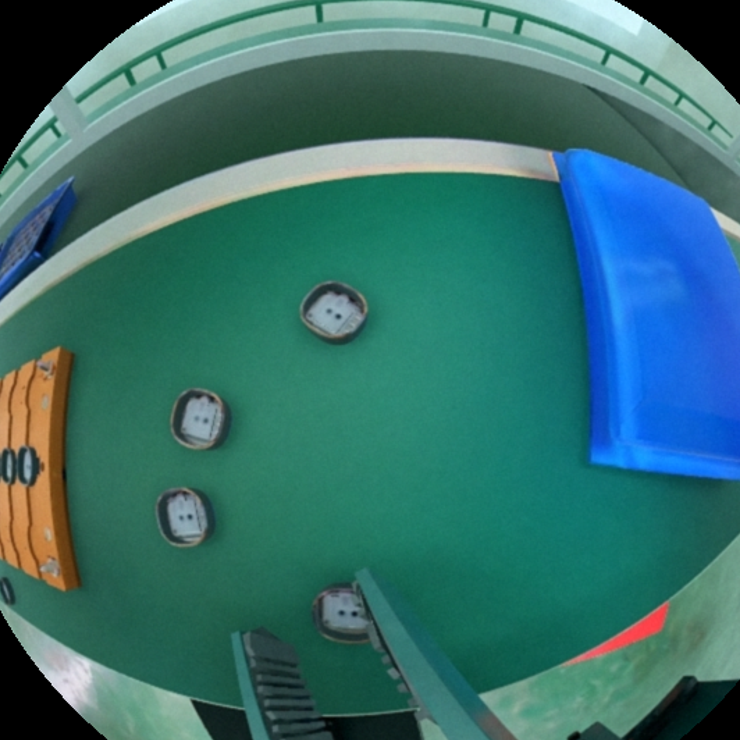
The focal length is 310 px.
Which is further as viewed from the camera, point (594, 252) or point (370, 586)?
point (594, 252)

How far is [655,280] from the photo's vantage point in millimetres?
101

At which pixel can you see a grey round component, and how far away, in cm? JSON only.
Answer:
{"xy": [326, 310], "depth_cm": 13.6}

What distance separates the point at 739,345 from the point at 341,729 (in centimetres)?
74.4

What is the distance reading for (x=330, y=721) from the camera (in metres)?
0.283

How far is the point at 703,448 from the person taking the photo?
0.079m

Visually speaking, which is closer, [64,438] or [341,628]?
[341,628]

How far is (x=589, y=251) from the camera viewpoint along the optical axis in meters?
0.136

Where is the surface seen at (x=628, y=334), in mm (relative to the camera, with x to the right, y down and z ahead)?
(112, -18, 102)

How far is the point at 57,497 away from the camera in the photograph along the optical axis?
0.106 m

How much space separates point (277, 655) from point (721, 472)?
0.221 metres

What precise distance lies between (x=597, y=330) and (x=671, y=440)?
0.210 feet

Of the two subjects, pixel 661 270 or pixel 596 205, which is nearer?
pixel 661 270

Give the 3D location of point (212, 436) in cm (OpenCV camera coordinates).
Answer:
(-6.9, 2.7, 12.1)

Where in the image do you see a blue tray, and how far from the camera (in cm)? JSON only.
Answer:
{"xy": [679, 326], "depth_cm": 9.1}

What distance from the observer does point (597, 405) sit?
0.111 meters

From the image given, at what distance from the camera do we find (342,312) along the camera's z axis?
13.5 cm

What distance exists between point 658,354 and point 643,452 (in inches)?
1.81

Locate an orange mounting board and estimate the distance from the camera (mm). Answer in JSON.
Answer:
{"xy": [43, 406], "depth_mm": 117}

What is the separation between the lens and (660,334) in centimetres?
9.3
